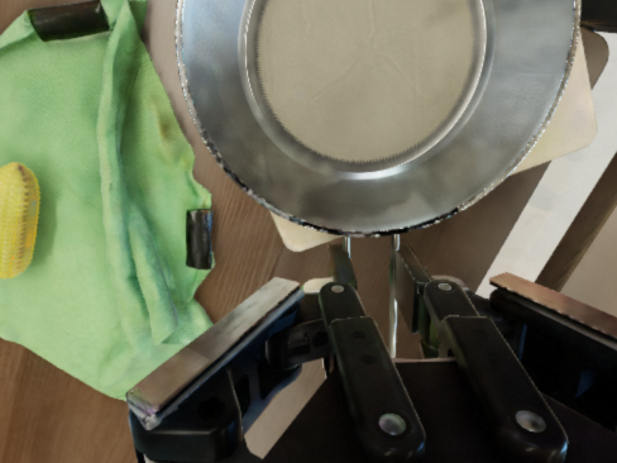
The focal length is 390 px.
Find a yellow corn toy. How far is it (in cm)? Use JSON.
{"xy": [6, 248], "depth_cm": 28.0}
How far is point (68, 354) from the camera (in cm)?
34.5
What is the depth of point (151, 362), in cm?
33.4
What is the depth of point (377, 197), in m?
0.164
